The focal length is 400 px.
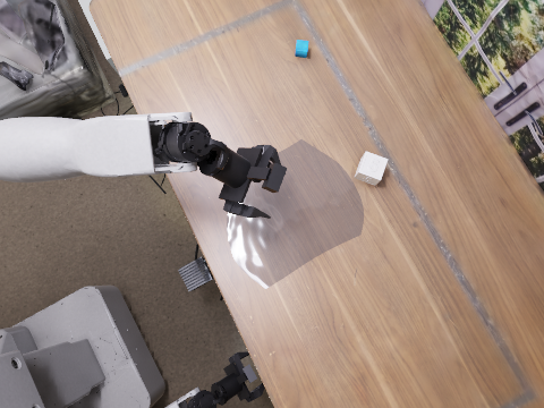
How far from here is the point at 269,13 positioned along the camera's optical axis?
97.5 centimetres

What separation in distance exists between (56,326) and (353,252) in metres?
1.167

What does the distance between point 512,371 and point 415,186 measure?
1.418 feet

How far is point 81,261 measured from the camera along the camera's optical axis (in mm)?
1735

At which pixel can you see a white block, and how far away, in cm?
(372, 167), 84.8 cm

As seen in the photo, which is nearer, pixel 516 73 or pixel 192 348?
pixel 516 73

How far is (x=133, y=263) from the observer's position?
68.13 inches

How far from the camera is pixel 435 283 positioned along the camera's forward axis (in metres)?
0.851

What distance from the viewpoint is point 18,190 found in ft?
5.894

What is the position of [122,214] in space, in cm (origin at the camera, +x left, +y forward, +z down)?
(65.9, 177.0, 4.7)

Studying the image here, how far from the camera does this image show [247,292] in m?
0.853

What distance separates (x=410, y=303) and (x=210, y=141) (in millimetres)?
549

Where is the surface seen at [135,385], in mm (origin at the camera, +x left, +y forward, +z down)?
(480, 1407, 639)

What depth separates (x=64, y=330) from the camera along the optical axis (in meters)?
1.443

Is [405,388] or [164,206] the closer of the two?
[405,388]

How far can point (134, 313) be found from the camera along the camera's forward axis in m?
1.692

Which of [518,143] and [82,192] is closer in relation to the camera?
[518,143]

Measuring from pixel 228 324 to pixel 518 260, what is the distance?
3.804 feet
